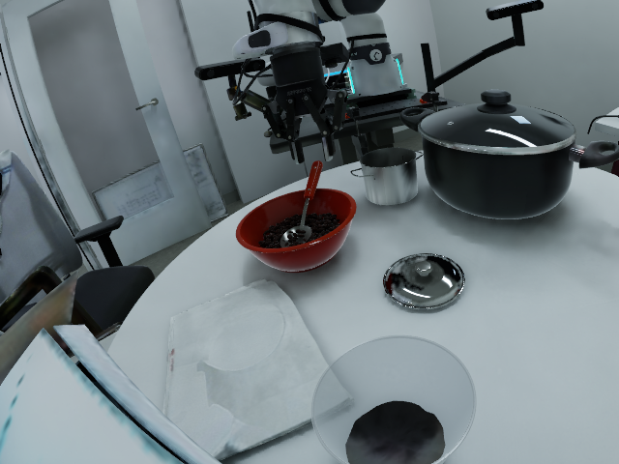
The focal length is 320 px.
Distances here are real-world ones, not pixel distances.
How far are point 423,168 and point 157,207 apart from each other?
1.975 meters

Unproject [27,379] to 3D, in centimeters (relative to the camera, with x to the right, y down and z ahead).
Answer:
(-10.8, 5.6, 8.0)

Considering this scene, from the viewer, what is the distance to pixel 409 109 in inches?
21.48

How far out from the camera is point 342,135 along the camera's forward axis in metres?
0.731

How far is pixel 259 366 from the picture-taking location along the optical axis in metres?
0.279

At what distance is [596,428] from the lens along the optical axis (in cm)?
14.3

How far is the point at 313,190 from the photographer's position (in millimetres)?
466

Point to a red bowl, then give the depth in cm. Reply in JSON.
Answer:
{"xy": [251, 231], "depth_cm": 45.0}

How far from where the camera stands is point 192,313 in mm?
365

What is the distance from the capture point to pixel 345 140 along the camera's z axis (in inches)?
64.67

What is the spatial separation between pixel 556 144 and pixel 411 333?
0.931 ft

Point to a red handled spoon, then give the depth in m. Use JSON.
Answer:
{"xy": [309, 186], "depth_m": 0.471}

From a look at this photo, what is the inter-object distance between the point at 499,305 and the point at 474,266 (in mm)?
68

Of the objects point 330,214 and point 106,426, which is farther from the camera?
point 330,214

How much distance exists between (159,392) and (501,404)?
1.050 feet

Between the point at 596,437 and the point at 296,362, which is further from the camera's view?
the point at 296,362

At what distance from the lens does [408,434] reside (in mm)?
184

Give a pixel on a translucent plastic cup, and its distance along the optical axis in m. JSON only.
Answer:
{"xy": [396, 416], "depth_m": 0.199}

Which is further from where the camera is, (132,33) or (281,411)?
(132,33)

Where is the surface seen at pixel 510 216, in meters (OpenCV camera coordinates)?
(0.261, -0.021, 0.363)
